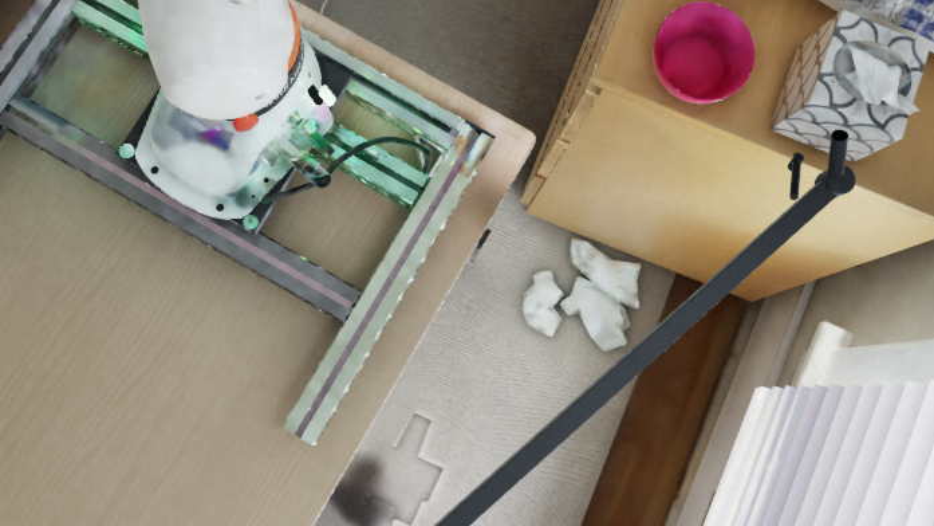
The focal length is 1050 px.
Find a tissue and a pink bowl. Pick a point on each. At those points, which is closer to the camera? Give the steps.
Tissue: at (540, 313), depth: about 193.8 cm
Pink bowl: at (709, 39), depth: about 126.9 cm
Compare the depths: 126.9 < 193.8
Closer to the camera: pink bowl
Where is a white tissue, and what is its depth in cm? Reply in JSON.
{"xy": [879, 82], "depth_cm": 112.6}
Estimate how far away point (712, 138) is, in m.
1.292
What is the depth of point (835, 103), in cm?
113.6
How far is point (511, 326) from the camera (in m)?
1.960
